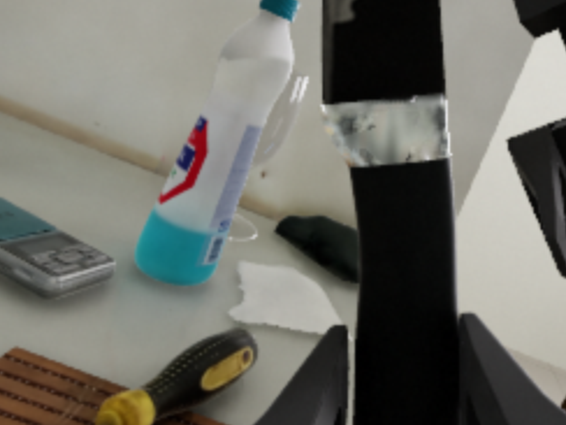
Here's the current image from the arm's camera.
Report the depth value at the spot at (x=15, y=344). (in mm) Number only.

381

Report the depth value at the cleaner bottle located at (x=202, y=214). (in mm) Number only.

484

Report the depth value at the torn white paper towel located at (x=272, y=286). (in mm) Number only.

545

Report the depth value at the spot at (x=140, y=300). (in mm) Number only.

468

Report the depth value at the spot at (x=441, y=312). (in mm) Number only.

103

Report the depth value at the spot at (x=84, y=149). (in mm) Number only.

770

